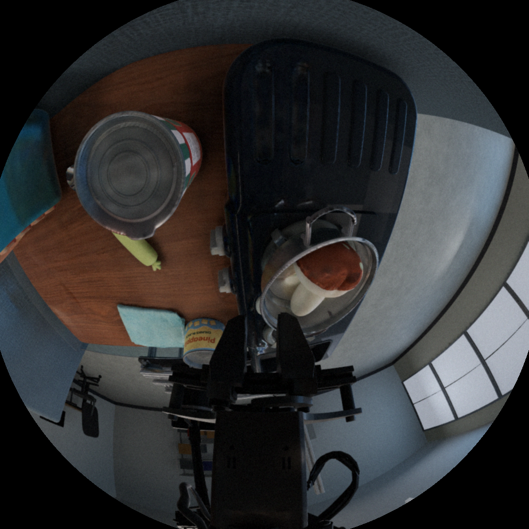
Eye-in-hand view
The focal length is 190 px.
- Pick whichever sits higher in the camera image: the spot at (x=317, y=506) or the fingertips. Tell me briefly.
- The fingertips are higher in the camera image.
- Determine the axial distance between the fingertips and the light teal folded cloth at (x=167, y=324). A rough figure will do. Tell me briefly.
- Roughly 3 inches ahead of the tips.
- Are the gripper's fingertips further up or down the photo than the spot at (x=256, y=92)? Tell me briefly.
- The gripper's fingertips are further down in the photo.
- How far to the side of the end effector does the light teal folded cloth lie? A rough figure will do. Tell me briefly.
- 6 inches to the left, more or less.
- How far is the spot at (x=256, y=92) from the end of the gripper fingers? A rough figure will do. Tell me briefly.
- Looks like 6 inches.
